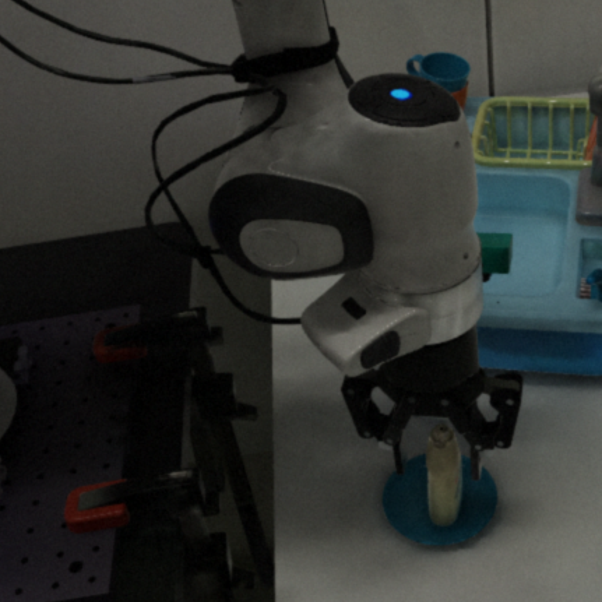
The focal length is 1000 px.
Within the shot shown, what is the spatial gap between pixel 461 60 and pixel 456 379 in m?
0.535

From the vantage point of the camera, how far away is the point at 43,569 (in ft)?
2.411

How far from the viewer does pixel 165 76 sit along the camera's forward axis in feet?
2.551

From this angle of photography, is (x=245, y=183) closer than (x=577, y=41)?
Yes

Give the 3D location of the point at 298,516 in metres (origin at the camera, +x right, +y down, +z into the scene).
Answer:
(-0.002, 0.186, 0.890)

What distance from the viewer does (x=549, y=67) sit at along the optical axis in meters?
1.340

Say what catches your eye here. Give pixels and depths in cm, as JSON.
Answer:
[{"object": "cream soap bottle", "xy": [444, 439], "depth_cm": 81.0}, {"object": "grey toy faucet", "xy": [595, 204], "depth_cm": 97.7}, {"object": "yellow-green dish rack", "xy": [483, 106], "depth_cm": 116.1}]

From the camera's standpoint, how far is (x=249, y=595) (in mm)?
1610

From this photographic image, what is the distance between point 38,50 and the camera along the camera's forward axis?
131.0 cm

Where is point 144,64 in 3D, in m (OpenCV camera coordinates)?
(-0.206, -0.312, 1.326)

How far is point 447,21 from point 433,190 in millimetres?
745

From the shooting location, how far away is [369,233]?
642 mm

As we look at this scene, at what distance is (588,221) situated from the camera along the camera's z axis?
973mm

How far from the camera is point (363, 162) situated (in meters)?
0.616

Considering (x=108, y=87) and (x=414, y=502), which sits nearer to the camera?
(x=414, y=502)

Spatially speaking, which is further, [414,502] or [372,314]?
[414,502]

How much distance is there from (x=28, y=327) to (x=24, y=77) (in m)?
0.517

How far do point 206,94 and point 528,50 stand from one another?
17.35 inches
